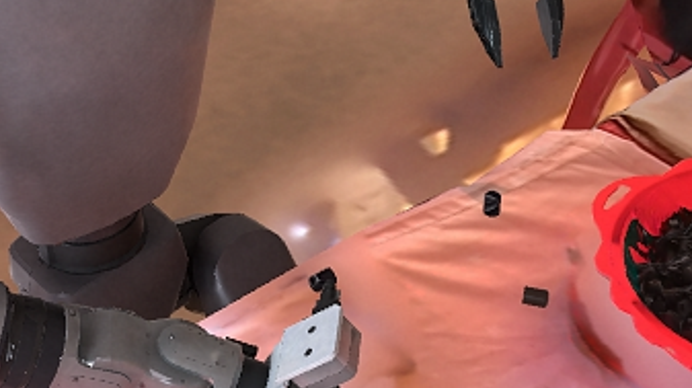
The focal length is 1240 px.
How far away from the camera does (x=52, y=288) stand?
3.334 feet

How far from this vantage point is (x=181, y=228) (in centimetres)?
112.3

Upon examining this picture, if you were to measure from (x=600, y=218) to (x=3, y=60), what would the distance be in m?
0.470

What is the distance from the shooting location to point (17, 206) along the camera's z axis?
0.904m

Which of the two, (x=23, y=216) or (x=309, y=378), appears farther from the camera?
(x=23, y=216)

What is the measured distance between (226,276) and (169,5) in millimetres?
330

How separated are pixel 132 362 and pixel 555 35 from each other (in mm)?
421

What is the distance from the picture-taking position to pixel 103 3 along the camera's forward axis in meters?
0.807

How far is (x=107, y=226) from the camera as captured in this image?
100.7cm

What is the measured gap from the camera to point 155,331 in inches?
32.56

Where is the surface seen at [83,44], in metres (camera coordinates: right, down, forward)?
(-0.173, -0.099, 0.812)

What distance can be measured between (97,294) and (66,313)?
230 millimetres

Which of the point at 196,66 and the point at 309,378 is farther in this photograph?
the point at 196,66

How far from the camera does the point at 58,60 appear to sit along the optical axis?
0.809 m

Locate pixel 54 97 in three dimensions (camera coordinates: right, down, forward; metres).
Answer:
(-0.196, -0.065, 0.828)

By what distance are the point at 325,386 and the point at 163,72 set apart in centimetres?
25.5

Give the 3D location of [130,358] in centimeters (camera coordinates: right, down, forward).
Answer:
(-13.9, 10.6, 79.7)

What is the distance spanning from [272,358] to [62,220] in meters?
0.209

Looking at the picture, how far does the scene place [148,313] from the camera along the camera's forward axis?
1067 mm

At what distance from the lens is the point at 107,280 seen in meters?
1.025
